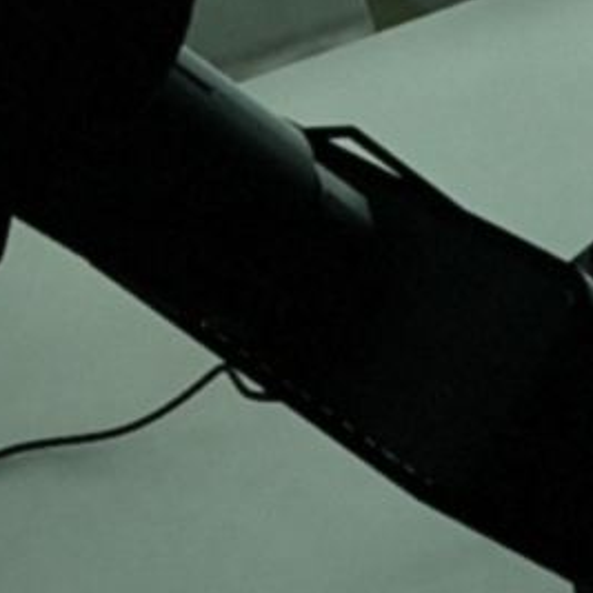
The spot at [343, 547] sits 93cm from the camera.
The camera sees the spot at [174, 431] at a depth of 104cm.
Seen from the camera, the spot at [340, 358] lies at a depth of 36cm.
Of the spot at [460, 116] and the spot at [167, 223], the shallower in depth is the spot at [167, 223].
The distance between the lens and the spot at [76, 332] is 114cm.
